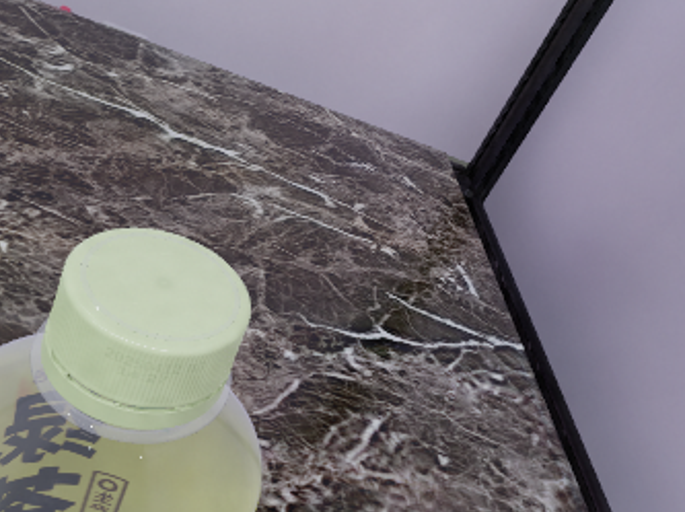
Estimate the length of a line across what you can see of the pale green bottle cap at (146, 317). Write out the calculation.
True span ≈ 2.8 cm
Edge pixels: (57, 288), (238, 348)
Span in the image = √((238 - 57)² + (348 - 288)²) = 191 px
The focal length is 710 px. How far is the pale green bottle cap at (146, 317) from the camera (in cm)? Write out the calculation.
Depth = focal length × true span / span in the image = 710 × 2.8 / 191 = 10.4 cm
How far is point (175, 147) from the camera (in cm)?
53.7
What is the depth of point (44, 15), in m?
0.59
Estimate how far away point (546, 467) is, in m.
0.46
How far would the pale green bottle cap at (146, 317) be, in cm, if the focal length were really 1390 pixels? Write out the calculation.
Depth = focal length × true span / span in the image = 1390 × 2.8 / 191 = 20.4 cm
